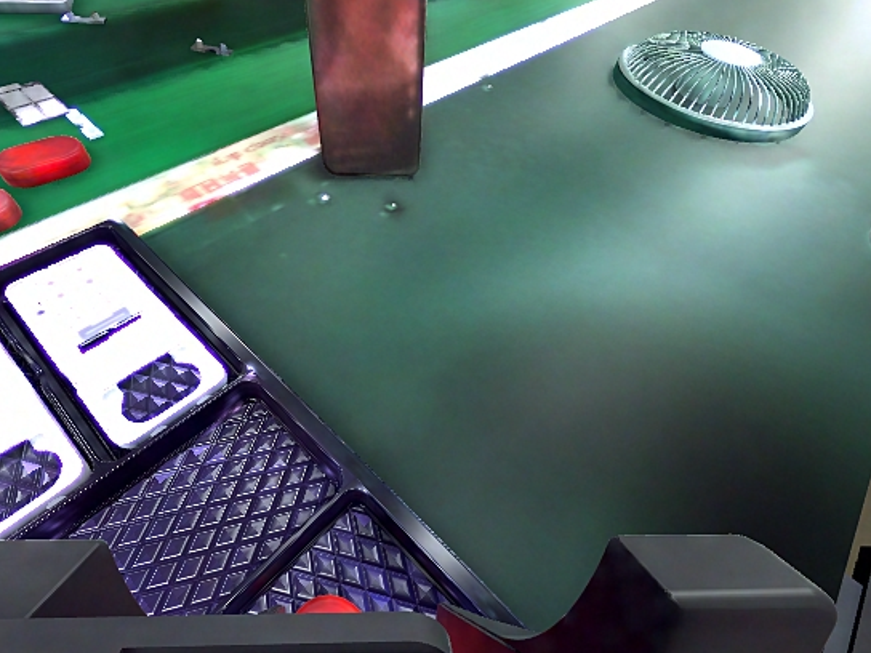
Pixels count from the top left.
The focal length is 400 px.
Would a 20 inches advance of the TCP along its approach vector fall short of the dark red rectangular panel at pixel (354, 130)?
no

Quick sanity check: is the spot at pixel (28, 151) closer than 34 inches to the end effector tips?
yes

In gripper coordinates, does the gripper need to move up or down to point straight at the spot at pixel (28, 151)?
In the end effector's frame, the vertical direction toward the spot at pixel (28, 151) is up.

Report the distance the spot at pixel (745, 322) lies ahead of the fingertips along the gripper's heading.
The approach-axis offset between the TCP and the spot at pixel (745, 322) is 6.0 inches.

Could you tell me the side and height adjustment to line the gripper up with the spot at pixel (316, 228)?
Getting the TCP in line with the spot at pixel (316, 228) takes 1.3 inches to the left and 5.3 inches up.

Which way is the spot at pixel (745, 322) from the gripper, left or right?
Relative to my fingers, the spot at pixel (745, 322) is on my right.

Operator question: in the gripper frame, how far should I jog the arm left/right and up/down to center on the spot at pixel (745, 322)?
In the end effector's frame, pointing the fingers straight at the spot at pixel (745, 322) calls for a shift of 10.4 inches to the right and 2.9 inches up.

